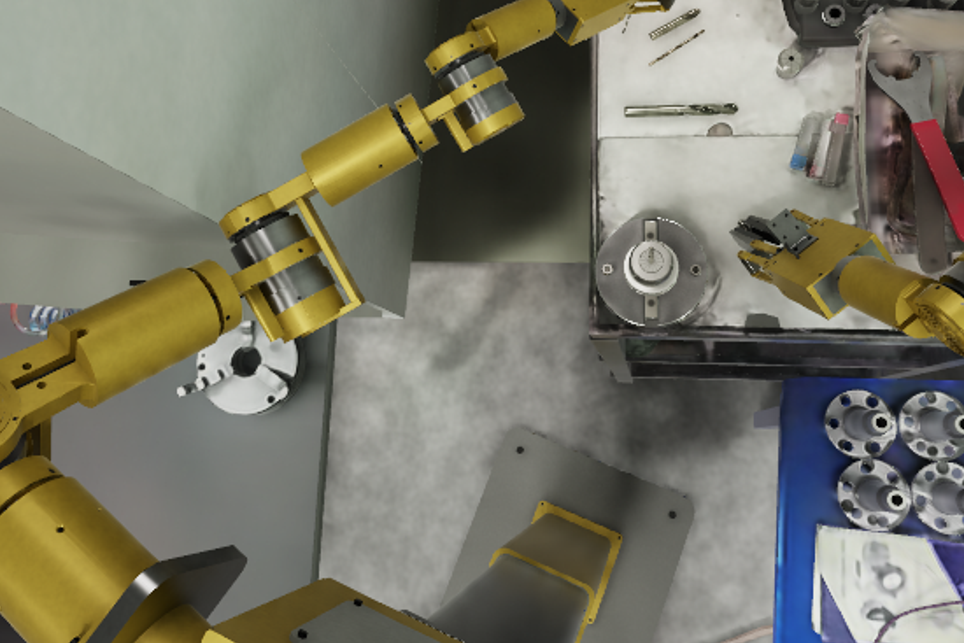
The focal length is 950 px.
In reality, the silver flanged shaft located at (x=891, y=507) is 0.3 feet wide.
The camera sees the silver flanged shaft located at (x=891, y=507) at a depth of 4.0 feet.
